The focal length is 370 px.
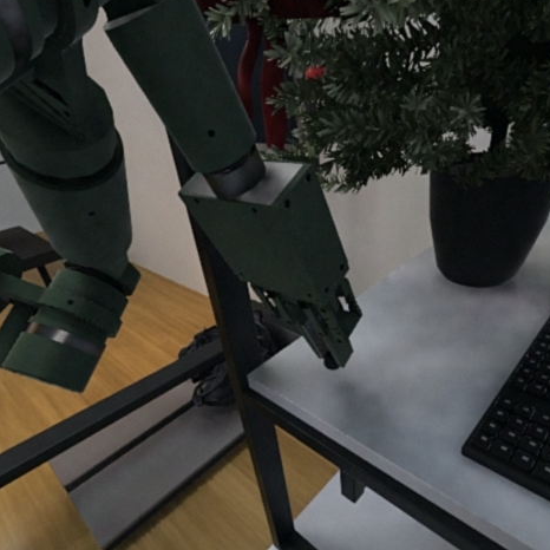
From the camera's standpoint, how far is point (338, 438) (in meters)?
0.35

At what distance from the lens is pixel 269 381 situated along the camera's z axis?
1.392 ft

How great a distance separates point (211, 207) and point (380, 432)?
0.831 ft

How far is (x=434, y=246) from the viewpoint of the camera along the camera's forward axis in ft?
1.91

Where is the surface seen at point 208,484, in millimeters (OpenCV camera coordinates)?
(-258, 839, 1396)

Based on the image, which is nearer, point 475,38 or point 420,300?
point 475,38

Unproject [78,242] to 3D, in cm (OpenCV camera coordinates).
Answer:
(-13.6, -1.8, 28.0)

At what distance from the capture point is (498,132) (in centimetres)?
50.4

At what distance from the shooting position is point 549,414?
0.30m

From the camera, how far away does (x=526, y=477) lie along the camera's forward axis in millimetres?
260

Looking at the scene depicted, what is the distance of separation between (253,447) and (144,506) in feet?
3.51

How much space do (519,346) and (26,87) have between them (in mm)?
495

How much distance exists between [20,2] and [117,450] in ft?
5.66

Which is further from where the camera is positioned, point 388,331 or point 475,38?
point 388,331

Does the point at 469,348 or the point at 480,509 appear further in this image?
the point at 469,348

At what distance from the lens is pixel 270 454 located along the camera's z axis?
513 millimetres

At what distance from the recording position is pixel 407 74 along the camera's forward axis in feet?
0.94

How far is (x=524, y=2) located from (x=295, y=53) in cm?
16.9

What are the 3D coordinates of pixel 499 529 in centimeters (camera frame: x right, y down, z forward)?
(16.6, 18.9, 24.1)

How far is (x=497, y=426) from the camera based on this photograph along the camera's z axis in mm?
301

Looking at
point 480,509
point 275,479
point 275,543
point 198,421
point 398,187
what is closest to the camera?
point 480,509

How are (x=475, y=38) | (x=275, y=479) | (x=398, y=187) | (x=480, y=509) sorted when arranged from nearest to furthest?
(x=480, y=509) → (x=475, y=38) → (x=275, y=479) → (x=398, y=187)

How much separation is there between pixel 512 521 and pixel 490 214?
0.36 meters
